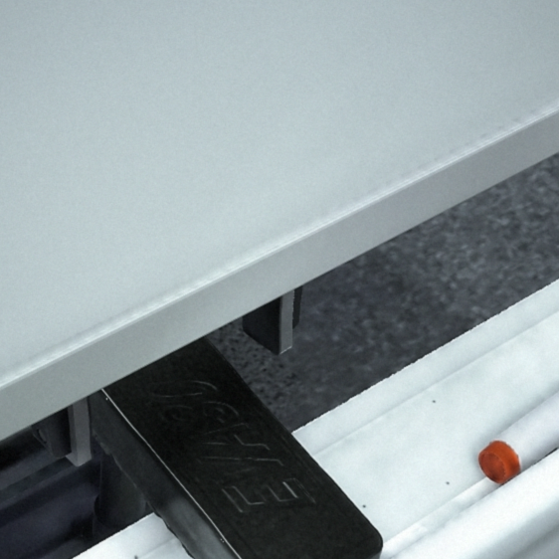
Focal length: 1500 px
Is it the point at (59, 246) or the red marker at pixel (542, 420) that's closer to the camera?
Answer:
The point at (59, 246)
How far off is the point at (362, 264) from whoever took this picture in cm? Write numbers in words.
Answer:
One hundred eighty centimetres
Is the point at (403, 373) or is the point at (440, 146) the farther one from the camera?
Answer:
The point at (403, 373)
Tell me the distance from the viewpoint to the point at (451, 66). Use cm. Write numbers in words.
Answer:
Thirty-four centimetres
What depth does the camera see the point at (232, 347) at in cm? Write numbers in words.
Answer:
One hundred sixty-eight centimetres
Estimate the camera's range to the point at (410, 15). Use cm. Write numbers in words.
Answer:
Thirty-two centimetres
